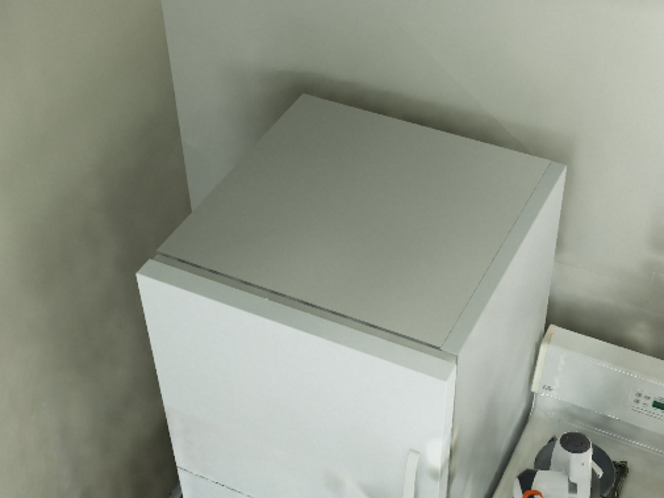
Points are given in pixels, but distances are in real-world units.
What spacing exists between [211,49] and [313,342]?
113.0 cm

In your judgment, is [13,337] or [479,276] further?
[13,337]

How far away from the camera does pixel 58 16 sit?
8.488 ft

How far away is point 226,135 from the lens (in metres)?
3.18

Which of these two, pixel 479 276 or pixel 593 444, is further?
pixel 593 444

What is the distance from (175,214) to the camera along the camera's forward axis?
132.46 inches

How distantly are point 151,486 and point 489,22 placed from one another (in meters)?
2.04

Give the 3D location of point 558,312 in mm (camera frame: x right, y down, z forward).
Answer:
(629, 176, 3023)

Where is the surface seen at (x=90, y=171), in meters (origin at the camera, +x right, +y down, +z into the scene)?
(-0.630, -0.202, 2.881)

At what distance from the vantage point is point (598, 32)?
8.000 feet

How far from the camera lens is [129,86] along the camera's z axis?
294.0 cm

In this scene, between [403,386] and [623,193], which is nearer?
[403,386]

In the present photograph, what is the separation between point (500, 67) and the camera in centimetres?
261.4

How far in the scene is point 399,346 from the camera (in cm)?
214.0

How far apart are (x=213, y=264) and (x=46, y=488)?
115.2cm

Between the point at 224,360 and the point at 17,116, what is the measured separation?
0.76m

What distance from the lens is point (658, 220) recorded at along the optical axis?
268.1 centimetres
